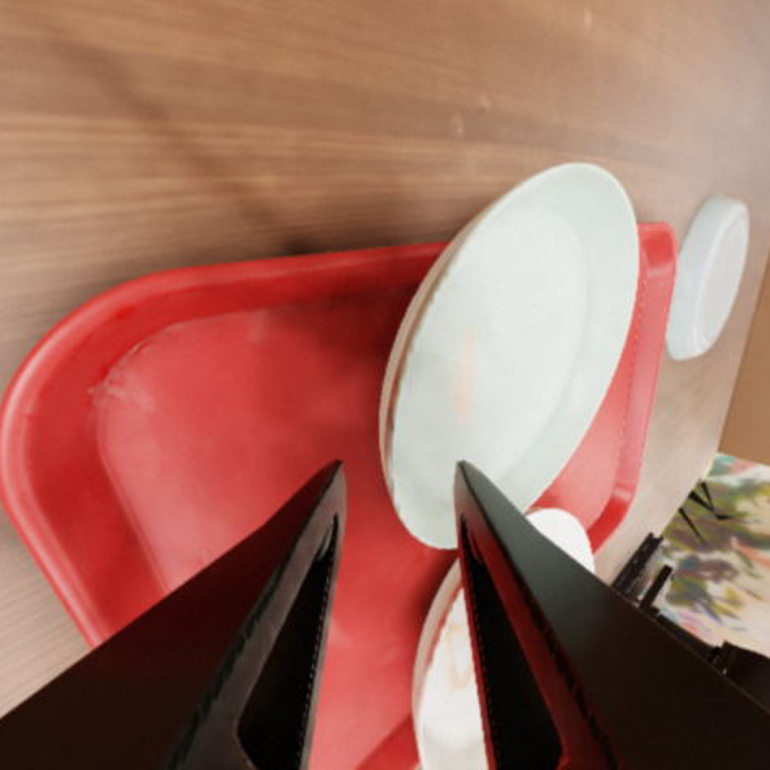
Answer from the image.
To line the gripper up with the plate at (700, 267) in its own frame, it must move 2 centimetres up.
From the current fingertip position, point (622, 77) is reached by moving 14 centimetres right, 14 centimetres up and 20 centimetres forward.
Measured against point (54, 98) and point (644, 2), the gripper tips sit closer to point (54, 98).
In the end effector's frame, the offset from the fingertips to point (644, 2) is 15 centimetres right, 18 centimetres up and 21 centimetres forward.
